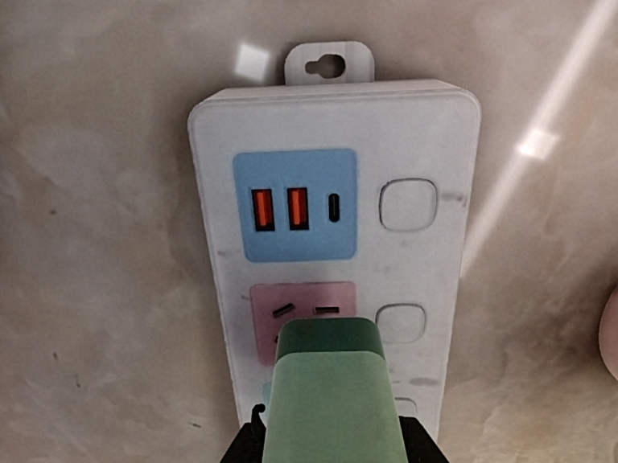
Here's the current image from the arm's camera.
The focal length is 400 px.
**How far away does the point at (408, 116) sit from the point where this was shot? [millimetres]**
103 mm

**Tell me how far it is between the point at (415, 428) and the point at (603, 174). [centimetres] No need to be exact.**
12 cm

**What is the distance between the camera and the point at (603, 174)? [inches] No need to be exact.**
6 in

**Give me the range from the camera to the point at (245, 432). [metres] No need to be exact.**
0.09 m

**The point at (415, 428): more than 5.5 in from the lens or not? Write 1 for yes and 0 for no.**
0

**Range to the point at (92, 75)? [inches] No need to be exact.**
5 in

